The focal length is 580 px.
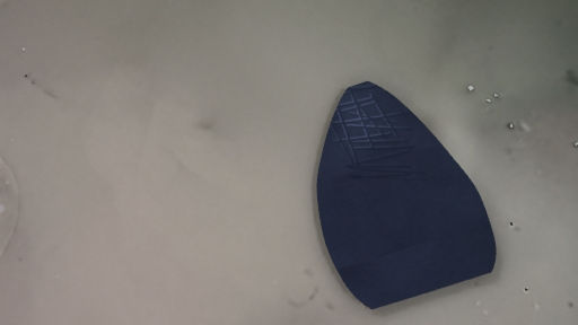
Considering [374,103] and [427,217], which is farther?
[374,103]

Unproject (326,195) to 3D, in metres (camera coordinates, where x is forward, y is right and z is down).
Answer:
(0.264, 0.017, 0.015)

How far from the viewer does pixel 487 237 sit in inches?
9.70

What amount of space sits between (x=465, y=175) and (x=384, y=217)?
1.60 inches

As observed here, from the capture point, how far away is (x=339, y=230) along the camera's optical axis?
10.14 inches

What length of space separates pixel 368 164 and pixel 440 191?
0.04 m

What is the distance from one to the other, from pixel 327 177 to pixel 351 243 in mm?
32

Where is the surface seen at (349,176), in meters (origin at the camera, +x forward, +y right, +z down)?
(0.266, 0.028, 0.007)

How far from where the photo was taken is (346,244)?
255 millimetres

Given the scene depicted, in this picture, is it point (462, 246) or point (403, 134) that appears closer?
point (462, 246)

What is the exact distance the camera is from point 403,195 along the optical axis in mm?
260

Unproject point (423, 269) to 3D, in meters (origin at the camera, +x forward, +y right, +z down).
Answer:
(0.247, 0.058, 0.046)

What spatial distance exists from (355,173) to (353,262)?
0.136 ft

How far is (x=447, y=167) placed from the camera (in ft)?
0.85

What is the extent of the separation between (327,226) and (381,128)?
0.05m

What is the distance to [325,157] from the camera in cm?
27.0

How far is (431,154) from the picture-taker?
0.26 metres

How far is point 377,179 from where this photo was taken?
0.868 feet

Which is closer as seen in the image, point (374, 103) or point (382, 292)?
point (382, 292)

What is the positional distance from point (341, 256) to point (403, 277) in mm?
28

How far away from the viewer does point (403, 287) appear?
0.804ft
